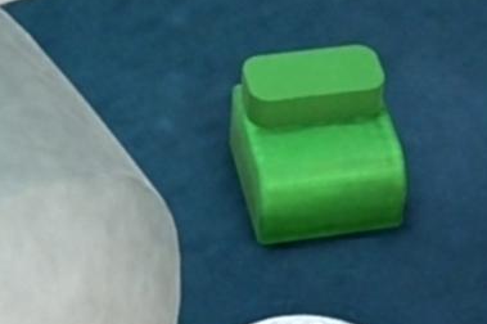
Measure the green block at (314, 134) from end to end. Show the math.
True span ≈ 8.0 cm
Opposite edges: (303, 50), (328, 235)
Span in pixels = √((328 − 303)² + (235 − 50)²) = 187 px
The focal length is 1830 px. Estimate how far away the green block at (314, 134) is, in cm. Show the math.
Depth = focal length × true span ÷ span in pixels = 1830 × 8.0 ÷ 187 = 78.3 cm
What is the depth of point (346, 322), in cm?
74.8
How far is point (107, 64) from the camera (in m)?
0.85
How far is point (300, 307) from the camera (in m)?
0.75
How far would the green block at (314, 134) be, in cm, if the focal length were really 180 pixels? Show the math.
Depth = focal length × true span ÷ span in pixels = 180 × 8.0 ÷ 187 = 7.7 cm
